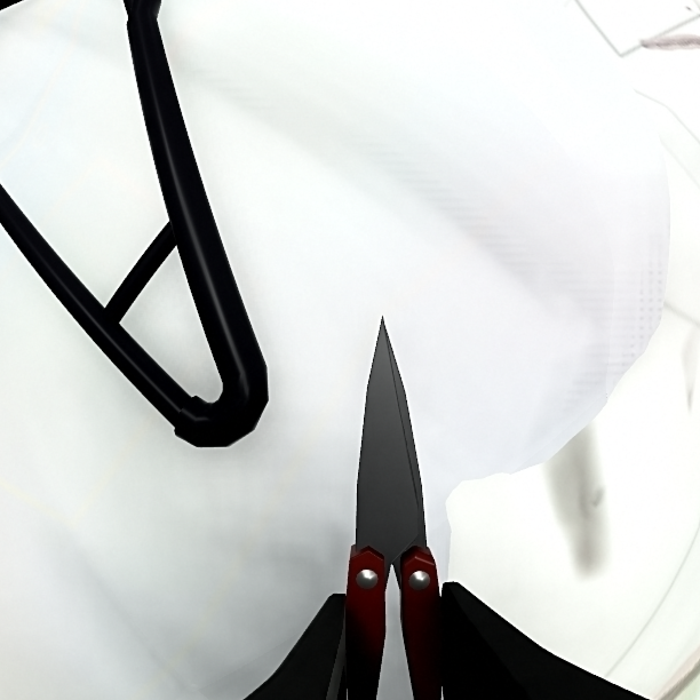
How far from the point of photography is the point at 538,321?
0.129m

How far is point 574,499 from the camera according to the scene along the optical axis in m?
0.142

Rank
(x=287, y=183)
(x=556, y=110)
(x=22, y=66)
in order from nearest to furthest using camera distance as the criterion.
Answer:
(x=556, y=110)
(x=287, y=183)
(x=22, y=66)

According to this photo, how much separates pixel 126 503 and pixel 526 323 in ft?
0.484

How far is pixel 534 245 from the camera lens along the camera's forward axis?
0.387 feet

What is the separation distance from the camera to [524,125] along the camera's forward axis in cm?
10.7

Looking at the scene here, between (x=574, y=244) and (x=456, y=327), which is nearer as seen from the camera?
(x=574, y=244)

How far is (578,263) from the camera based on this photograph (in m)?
0.116

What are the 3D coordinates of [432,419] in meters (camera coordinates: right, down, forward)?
(0.029, 0.024, 0.142)

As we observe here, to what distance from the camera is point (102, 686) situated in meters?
0.109

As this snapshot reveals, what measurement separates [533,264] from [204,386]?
112mm

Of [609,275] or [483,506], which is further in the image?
[483,506]

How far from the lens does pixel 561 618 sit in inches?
5.27

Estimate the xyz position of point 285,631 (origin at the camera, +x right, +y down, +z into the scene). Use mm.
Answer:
(-23, 95, 119)

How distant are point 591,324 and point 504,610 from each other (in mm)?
115

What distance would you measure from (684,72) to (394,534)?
32.5 centimetres

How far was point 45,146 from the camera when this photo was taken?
16.4 centimetres
